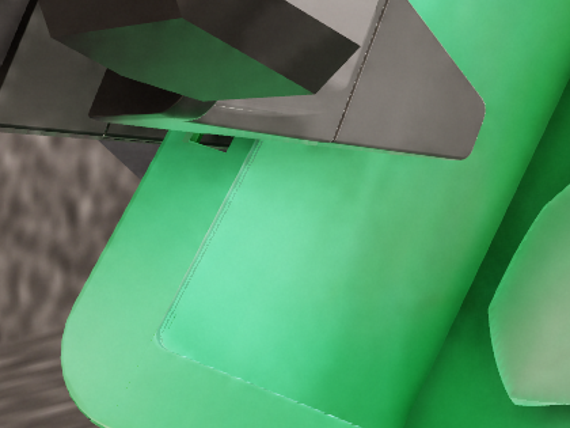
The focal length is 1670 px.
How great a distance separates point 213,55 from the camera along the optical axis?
184 millimetres

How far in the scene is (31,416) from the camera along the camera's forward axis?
1.411m

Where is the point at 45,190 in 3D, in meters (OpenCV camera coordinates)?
(-0.213, -0.020, 1.492)

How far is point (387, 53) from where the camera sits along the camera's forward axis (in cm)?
26.6

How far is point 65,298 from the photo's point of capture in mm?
1443

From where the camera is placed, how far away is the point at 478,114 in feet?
0.937

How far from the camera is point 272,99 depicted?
0.812ft

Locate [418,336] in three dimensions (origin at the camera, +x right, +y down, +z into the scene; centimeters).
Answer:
(2.8, 2.5, 34.5)

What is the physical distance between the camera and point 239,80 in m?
0.190

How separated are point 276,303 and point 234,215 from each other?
0.027m

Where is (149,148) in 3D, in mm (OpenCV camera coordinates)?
(-91, -44, 1125)

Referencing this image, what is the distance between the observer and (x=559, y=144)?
369 millimetres

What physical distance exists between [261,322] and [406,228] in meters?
0.051

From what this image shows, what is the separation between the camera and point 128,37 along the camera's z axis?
190 mm
